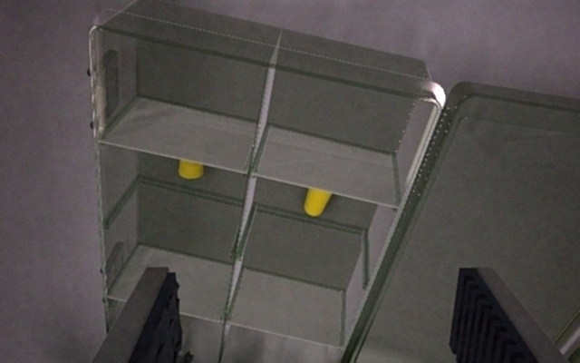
The distance between the lens and the divider at 268,309 is 27.1 centimeters.
The point at 458,339 sits 13.1 centimeters from the camera.
The distance from the camera to the point at 465,304 is 12.3 centimeters.
Relative to the camera, the point at 524,309 sits at a depth of 11.1 centimeters.
The camera's distance to the point at 459,296 comes out to 12.7 centimeters.
